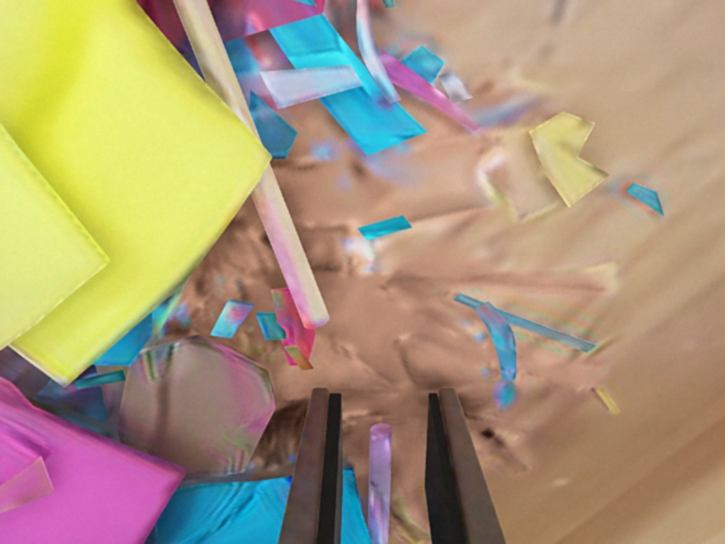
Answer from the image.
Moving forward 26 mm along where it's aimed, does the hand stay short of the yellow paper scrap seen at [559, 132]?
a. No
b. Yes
a. No
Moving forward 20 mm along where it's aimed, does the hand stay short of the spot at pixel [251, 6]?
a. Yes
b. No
b. No
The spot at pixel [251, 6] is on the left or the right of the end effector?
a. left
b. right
a. left
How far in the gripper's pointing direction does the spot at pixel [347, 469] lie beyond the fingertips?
0.005 m
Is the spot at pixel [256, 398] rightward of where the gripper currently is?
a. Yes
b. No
b. No
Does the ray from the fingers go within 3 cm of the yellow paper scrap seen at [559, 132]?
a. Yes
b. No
b. No
